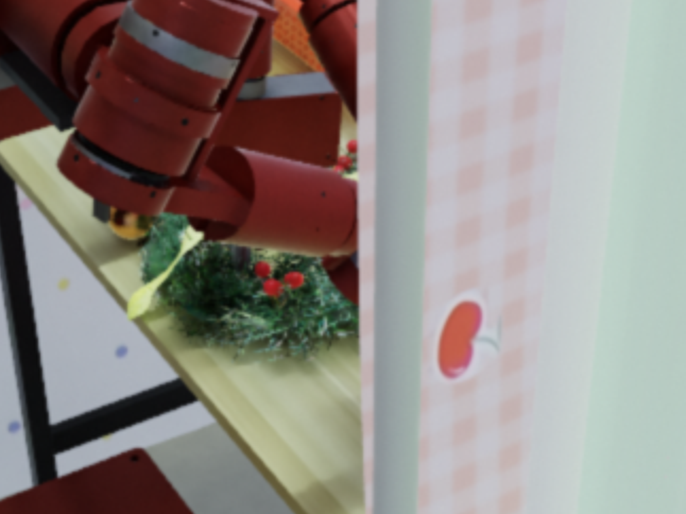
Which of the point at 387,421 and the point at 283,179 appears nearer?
the point at 387,421

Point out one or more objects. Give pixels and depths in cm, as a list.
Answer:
- green wreath (309, 306): 146.5 cm

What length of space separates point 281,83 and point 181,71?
1.405 ft

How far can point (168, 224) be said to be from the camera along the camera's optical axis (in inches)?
61.03

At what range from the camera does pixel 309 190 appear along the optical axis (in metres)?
1.127

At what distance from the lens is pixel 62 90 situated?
41.44 inches

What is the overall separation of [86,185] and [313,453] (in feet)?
1.422

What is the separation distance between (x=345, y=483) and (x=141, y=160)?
1.415 feet

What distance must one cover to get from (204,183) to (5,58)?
0.623 ft

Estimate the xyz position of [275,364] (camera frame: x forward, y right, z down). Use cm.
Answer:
(144.3, -6.1, 9.7)

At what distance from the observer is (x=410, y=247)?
85.8 cm

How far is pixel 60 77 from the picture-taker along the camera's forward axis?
1.051 m

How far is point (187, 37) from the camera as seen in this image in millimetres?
962

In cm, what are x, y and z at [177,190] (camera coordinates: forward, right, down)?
(102.9, -10.7, -4.3)

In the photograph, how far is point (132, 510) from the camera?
6.493ft

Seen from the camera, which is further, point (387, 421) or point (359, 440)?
point (359, 440)

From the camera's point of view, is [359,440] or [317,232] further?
[359,440]

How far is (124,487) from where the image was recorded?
6.607 ft
